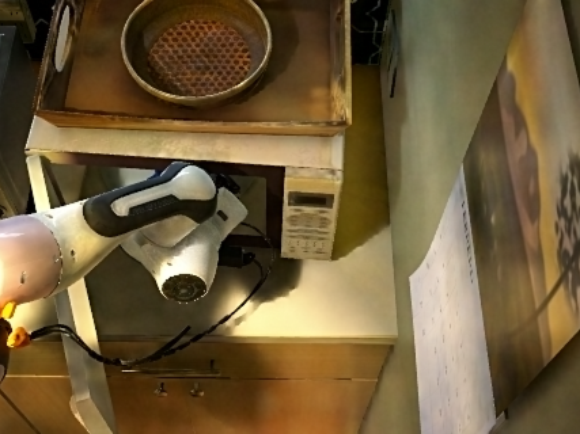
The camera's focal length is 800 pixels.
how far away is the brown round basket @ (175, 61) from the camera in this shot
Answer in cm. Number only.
137
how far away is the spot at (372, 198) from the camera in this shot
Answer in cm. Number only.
161
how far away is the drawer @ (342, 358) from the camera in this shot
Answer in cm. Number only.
157
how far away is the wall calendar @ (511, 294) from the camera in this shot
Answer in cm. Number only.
73
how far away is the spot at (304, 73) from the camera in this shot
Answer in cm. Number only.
137
